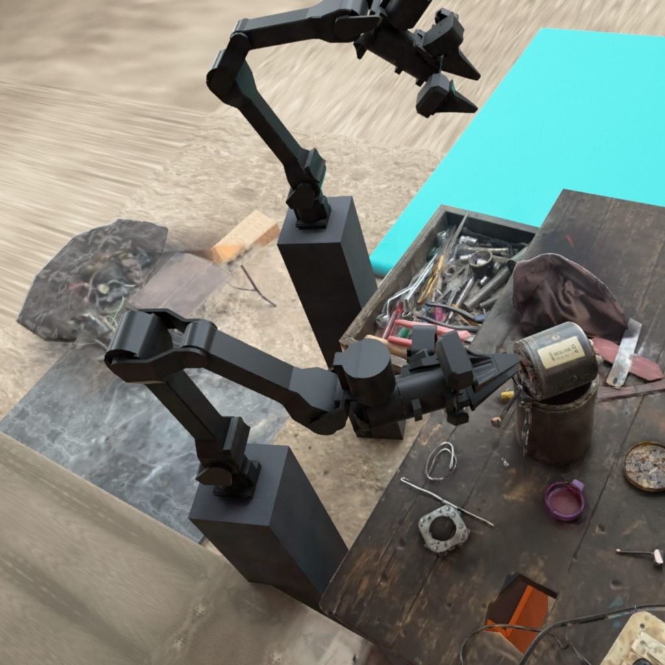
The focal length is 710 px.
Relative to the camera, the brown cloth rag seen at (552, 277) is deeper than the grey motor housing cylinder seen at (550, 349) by 266 mm.
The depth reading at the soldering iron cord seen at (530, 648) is 848 mm.
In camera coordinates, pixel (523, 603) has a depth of 1394 mm.
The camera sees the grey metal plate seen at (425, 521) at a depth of 1021 mm.
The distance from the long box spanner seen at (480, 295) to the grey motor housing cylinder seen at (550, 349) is 499 mm.
